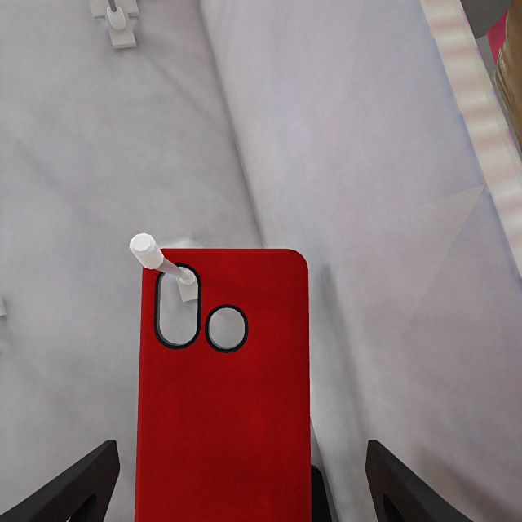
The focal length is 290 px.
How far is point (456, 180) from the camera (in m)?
0.071
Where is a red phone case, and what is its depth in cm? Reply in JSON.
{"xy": [245, 464], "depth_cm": 12.5}
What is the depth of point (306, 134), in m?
0.134
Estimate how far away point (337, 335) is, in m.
0.157
